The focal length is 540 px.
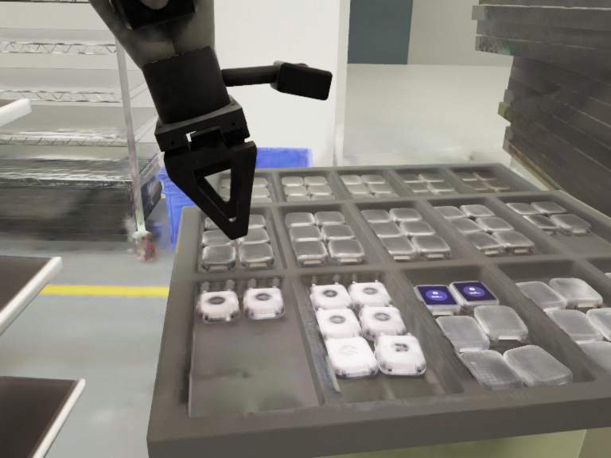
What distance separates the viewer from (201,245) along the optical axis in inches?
24.39

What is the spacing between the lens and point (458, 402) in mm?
367

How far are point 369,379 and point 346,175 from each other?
22.26 inches

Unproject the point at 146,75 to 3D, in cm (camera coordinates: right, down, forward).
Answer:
(-11.7, -11.3, 40.0)

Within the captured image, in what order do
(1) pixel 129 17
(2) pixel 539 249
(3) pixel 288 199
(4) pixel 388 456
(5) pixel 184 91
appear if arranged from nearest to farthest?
(1) pixel 129 17
(5) pixel 184 91
(2) pixel 539 249
(4) pixel 388 456
(3) pixel 288 199

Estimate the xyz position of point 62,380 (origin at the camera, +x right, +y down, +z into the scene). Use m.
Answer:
(-0.282, 0.176, 0.630)

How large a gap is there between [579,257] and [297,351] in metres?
0.336

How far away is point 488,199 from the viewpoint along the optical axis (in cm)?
75.1

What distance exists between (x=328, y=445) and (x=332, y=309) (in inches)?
6.01

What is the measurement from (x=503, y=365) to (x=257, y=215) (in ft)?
1.235

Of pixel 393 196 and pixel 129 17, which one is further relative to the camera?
pixel 393 196

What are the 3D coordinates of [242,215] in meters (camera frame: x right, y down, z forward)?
(-0.050, -0.010, 0.430)

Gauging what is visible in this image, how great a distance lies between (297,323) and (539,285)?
0.802ft

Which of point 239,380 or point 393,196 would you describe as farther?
point 393,196

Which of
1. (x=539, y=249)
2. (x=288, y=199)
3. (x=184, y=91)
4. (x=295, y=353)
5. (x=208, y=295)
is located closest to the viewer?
(x=184, y=91)

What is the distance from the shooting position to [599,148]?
80.5 centimetres

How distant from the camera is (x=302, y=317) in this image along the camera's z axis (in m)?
0.461

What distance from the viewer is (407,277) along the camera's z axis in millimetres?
549

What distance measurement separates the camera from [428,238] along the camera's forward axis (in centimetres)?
63.8

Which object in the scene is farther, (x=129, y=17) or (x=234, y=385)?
(x=234, y=385)

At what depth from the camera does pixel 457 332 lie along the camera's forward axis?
18.01 inches

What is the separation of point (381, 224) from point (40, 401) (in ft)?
1.443

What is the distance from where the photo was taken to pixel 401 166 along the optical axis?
0.967m
